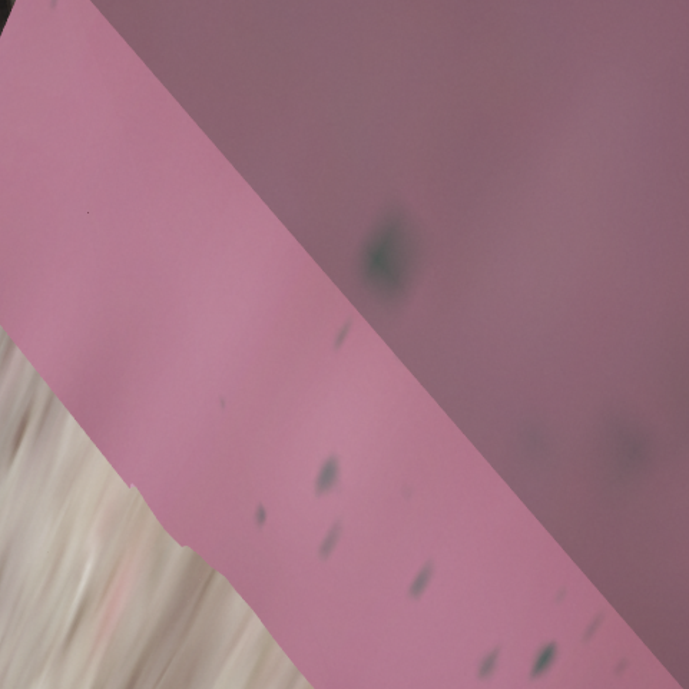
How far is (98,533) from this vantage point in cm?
108.5

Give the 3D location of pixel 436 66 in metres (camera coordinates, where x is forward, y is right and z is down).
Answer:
(0.840, 0.031, -0.095)

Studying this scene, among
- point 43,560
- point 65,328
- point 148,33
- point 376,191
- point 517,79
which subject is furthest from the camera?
point 43,560

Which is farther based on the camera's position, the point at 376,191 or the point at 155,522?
the point at 155,522

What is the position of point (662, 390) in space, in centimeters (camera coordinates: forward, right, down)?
(79.9, 10.3, 1.5)

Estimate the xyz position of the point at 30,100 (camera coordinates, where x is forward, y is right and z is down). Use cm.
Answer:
(101.8, -13.0, -10.1)

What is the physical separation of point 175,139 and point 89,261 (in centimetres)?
8.0

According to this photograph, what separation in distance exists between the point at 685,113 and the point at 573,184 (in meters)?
0.054

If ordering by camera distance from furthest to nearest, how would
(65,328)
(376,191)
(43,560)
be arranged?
(43,560) → (65,328) → (376,191)

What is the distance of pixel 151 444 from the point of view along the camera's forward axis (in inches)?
39.48

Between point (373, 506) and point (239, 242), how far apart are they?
115 millimetres

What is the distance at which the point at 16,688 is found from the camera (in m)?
1.162

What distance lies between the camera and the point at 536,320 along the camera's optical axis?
0.833 metres

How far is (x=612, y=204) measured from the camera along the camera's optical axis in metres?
0.797

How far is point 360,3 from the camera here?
2.822 ft

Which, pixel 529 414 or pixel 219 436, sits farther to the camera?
pixel 219 436

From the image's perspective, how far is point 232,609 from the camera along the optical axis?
3.347 ft

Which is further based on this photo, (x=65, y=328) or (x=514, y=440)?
(x=65, y=328)

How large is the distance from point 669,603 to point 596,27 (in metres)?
0.192

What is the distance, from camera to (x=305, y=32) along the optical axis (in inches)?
34.78

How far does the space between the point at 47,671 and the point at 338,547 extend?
0.258 meters

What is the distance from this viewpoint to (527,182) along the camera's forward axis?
0.822m

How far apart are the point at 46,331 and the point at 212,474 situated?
10.7 centimetres
